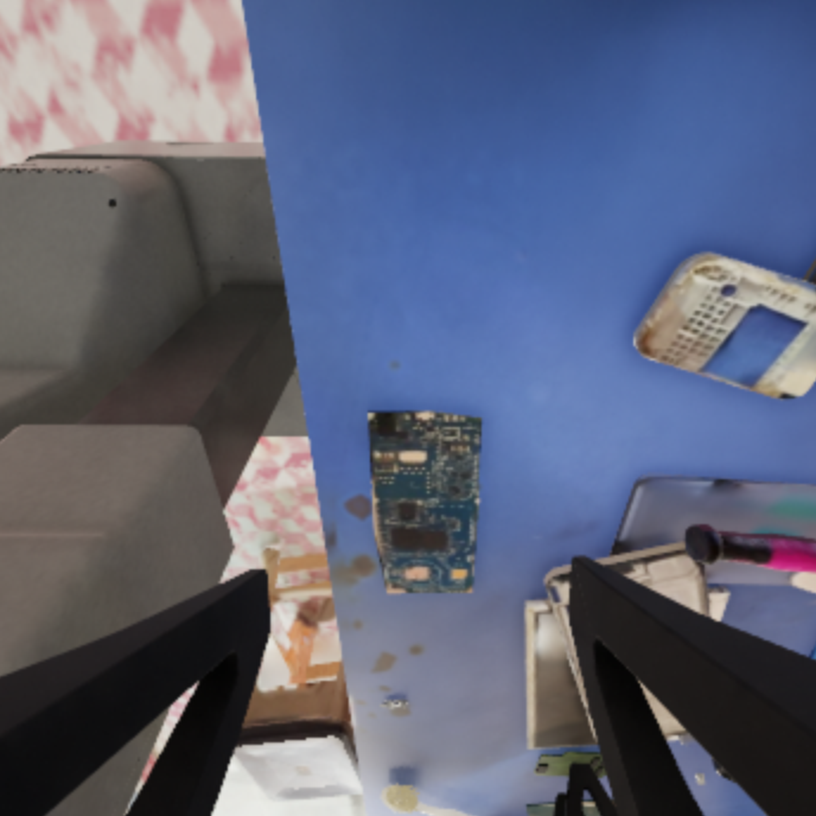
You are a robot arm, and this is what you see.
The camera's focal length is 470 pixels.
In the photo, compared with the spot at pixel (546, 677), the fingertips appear higher.
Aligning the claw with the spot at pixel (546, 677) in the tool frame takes 3 inches right and 7 inches down.
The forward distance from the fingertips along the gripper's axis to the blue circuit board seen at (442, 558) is 5 inches.
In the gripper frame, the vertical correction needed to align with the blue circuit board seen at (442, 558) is 3 inches down.
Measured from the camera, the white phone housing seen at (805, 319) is 7 inches away.
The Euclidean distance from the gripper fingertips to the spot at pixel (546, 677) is 10 inches.
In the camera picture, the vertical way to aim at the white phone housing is up.
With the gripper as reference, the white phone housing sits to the right.
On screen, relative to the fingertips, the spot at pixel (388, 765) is lower.
